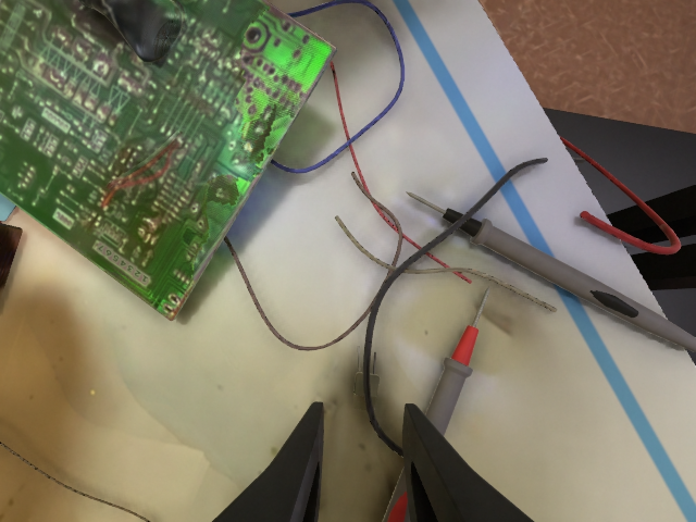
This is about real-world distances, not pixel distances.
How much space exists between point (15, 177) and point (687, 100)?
154.5 centimetres

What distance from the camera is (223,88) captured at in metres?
0.144

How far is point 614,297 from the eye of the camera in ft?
0.544

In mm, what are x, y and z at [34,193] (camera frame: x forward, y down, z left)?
(160, -31, 142)

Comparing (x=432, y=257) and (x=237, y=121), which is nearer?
(x=237, y=121)

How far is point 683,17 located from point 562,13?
1.249 ft

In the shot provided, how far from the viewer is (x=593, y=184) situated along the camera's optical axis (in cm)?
75.8

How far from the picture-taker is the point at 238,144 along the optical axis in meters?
0.145

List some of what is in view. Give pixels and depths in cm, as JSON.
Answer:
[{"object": "grey multimeter probe", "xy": [442, 405], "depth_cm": 15.6}]

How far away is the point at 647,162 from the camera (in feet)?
2.519

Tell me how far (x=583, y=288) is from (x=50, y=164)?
250 millimetres

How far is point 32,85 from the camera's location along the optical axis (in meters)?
0.155

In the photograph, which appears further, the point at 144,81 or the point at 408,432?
the point at 144,81

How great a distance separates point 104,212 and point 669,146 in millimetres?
1046

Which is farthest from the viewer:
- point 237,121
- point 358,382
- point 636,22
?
point 636,22

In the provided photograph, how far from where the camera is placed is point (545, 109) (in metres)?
0.778

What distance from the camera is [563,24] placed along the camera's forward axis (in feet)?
3.561

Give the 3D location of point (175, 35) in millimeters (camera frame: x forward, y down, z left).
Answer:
(143, -91, 70)
